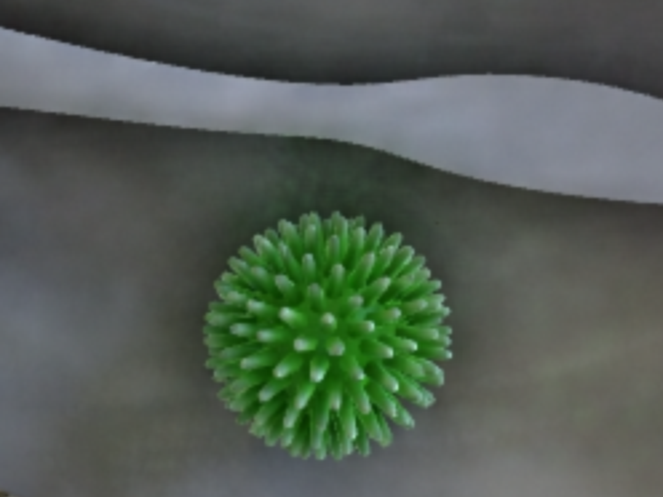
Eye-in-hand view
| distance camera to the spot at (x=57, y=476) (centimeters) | 13 |
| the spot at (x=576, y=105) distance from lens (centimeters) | 11 |
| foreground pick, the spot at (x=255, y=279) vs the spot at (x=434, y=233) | spot at (x=255, y=279) |
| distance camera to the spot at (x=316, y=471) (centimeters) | 14 |
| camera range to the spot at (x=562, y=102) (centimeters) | 11 |
